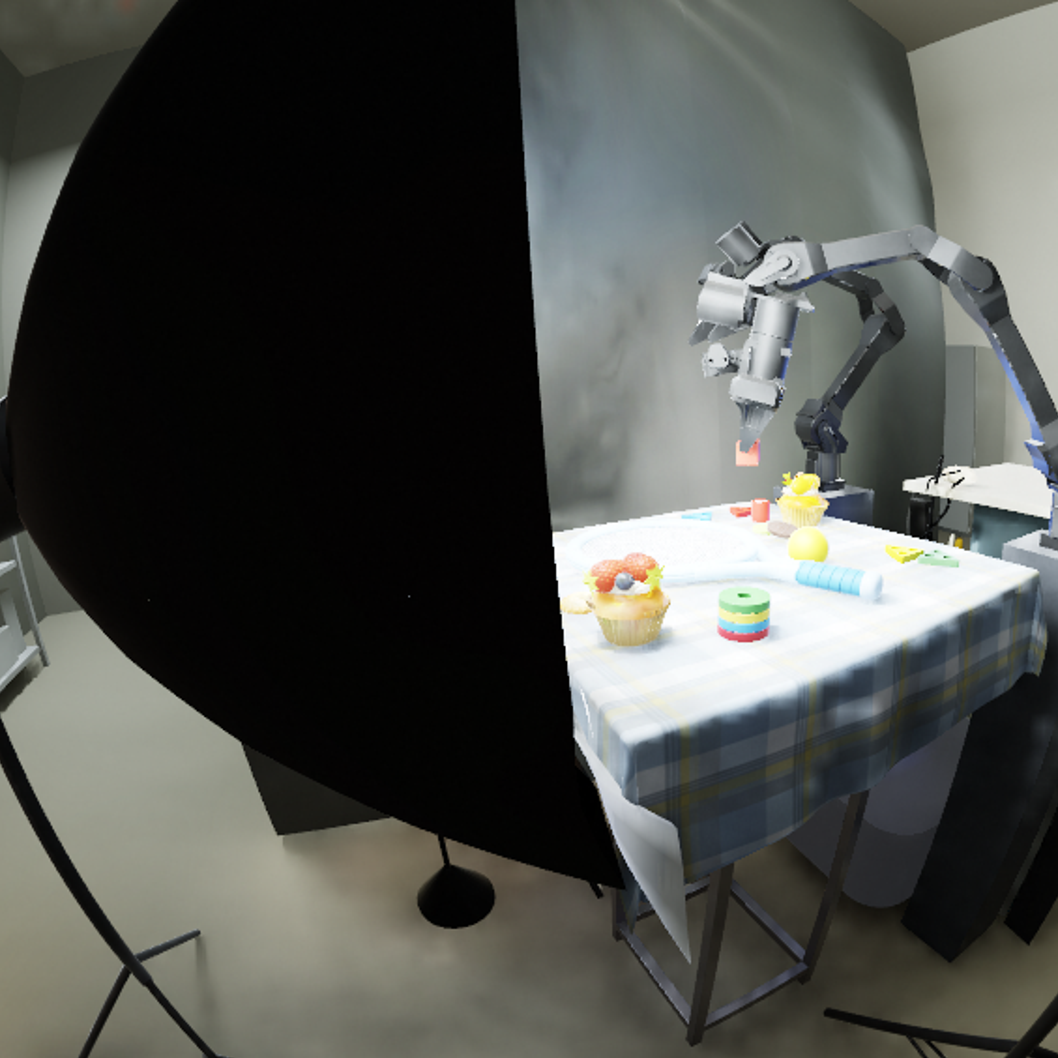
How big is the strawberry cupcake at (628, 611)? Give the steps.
Actual size ~ 6.9 cm
Edges: (620, 560), (635, 646)
Size in the image = sqrt((635 - 620)**2 + (646 - 560)**2) = 87 px
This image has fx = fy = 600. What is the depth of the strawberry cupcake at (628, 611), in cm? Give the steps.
Distance from the camera = focal length * actual size / size in the image = 600 * 6.9 / 87 = 47.6 cm
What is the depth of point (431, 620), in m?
0.25
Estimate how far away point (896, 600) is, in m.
0.51
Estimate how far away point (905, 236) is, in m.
0.59
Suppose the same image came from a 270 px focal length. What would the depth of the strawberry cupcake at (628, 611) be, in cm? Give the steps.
Distance from the camera = focal length * actual size / size in the image = 270 * 6.9 / 87 = 21.4 cm
